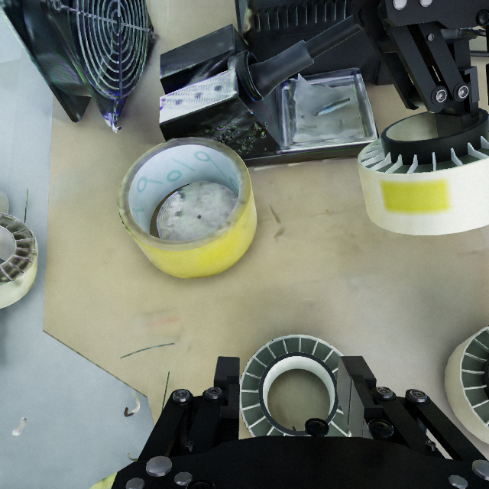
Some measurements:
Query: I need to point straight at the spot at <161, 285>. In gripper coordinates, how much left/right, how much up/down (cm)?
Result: Left by 7.5 cm, down by 1.5 cm
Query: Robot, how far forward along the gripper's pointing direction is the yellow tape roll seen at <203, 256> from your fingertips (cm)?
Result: 12.5 cm
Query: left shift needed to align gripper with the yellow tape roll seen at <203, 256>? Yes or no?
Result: Yes
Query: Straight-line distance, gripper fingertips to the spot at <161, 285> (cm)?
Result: 17.1 cm
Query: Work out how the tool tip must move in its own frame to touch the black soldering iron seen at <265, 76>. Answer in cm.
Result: Left by 0.2 cm, up by 12.9 cm, forward by 17.3 cm
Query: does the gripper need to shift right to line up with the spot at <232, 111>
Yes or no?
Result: No
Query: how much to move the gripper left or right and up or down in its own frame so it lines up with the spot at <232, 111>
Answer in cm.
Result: Left by 2.4 cm, up by 10.5 cm
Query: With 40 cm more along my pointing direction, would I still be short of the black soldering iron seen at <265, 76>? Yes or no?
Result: No
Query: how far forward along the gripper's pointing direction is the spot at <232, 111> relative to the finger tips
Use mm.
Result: 157 mm
